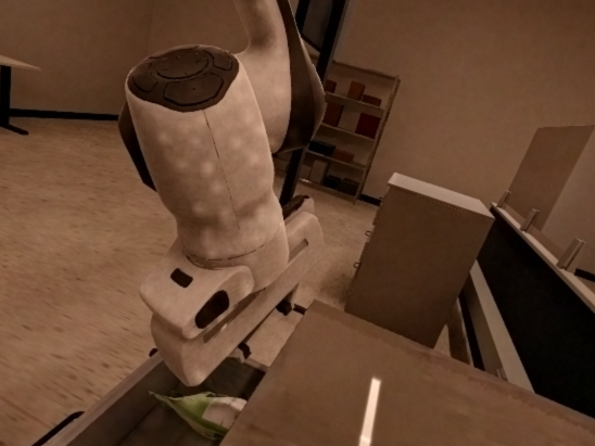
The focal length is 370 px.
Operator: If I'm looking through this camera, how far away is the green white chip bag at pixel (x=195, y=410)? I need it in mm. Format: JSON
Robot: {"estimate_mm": 552}
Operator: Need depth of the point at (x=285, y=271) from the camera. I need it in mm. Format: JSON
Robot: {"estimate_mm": 378}
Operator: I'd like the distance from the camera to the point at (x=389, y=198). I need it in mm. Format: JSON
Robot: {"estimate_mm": 2200}
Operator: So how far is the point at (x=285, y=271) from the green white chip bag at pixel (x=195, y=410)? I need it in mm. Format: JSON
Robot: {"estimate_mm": 317}
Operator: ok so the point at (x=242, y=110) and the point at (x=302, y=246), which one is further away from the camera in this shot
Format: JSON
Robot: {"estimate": "point at (x=302, y=246)"}
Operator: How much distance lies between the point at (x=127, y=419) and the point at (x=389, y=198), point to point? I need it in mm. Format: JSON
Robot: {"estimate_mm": 1879}
